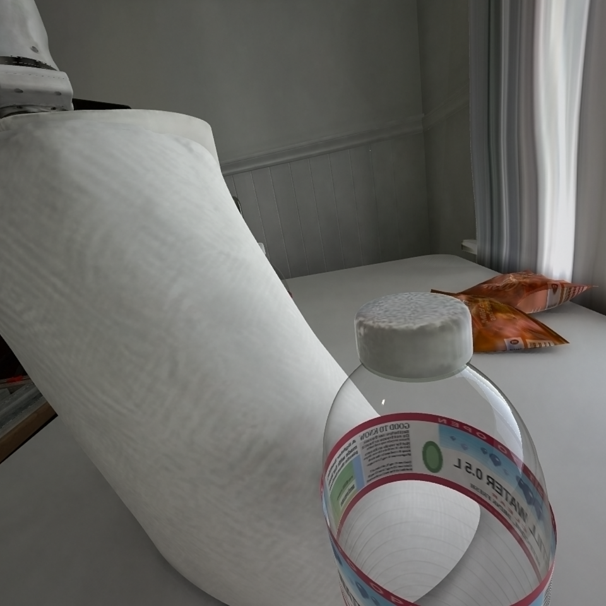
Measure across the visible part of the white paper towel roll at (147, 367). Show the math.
Actual size ≈ 13.6 cm
Opposite edges: (63, 422), (281, 282)
Size in pixels = √((281 − 63)² + (422 − 282)²) = 259 px
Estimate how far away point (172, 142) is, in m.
0.16
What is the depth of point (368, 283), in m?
0.78
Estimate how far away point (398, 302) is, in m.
0.08
